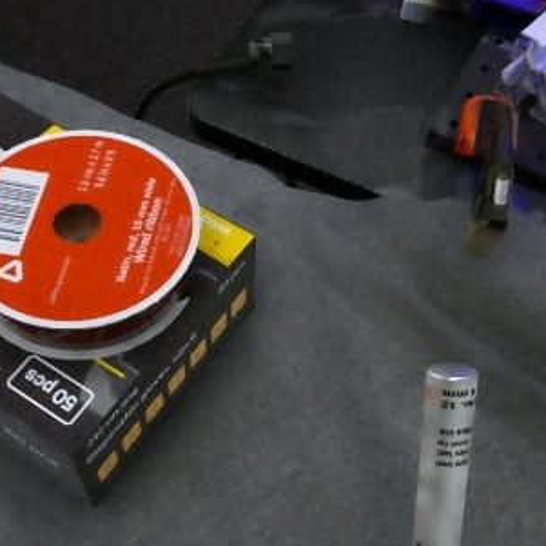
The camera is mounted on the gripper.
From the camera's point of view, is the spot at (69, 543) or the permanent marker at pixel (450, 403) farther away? The spot at (69, 543) is the more distant one.
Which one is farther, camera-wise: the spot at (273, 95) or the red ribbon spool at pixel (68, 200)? That would be the spot at (273, 95).
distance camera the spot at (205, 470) That's 34.5 cm.
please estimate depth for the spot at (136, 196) Somewhere near 32.7 cm.
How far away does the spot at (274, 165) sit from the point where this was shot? 47.0 cm, roughly.
